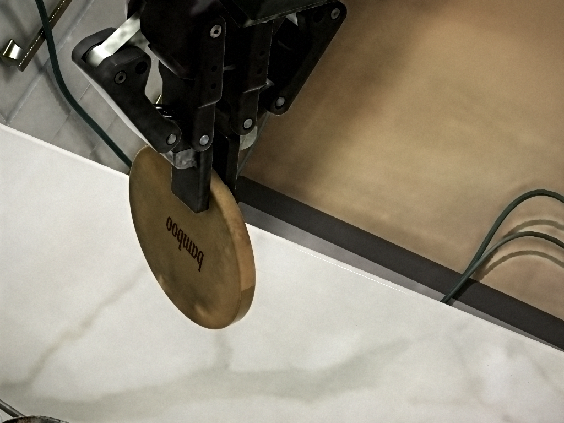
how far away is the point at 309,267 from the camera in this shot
~0.88m
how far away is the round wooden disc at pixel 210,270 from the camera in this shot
~0.75m
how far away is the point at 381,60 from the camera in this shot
~2.09m
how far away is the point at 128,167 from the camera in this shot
~1.79m
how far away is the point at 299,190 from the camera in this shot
~2.02m
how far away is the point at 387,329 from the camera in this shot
~0.85m
